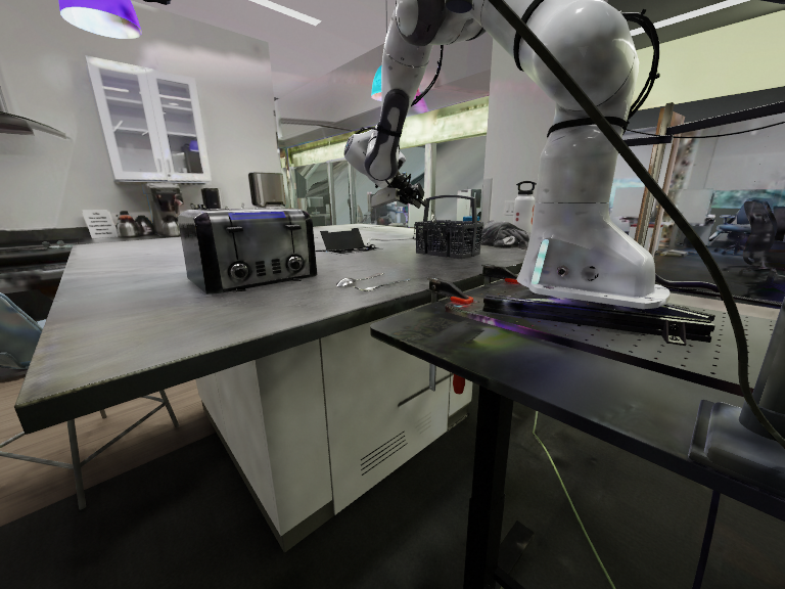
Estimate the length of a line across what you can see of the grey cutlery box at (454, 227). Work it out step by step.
Real size ~ 25.3 cm
Edge pixels: (414, 227), (482, 227)
Size in the image = 482 - 414 = 68 px
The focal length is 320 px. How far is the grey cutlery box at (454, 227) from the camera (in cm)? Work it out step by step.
Distance from the camera = focal length * real size / size in the image = 320 * 25.3 / 68 = 119.1 cm
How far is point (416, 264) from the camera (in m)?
1.06
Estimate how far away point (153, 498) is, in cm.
132.5
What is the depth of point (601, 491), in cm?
133.4
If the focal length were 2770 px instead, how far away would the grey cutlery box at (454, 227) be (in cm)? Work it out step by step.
Distance from the camera = focal length * real size / size in the image = 2770 * 25.3 / 68 = 1030.6 cm
